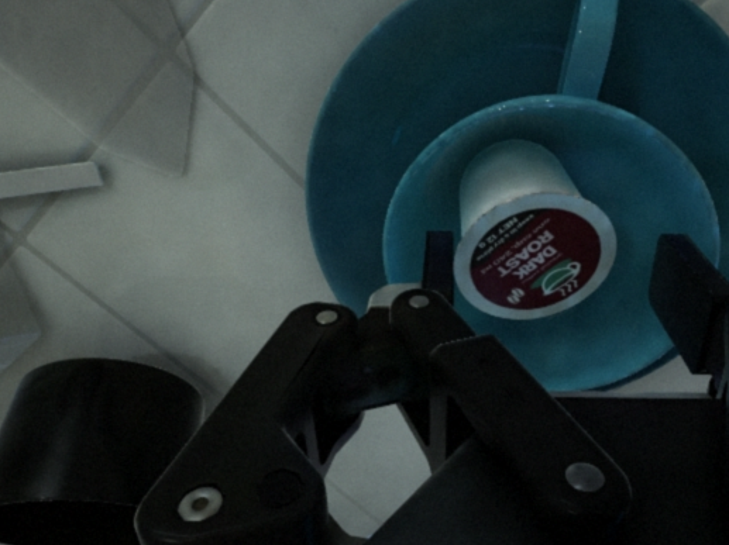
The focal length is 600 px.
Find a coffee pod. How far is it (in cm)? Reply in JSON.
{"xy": [521, 190], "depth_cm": 17.6}
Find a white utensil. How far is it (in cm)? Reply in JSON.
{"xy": [71, 180], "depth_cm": 23.4}
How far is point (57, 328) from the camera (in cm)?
27.7
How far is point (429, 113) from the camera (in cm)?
21.4
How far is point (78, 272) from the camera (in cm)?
26.2
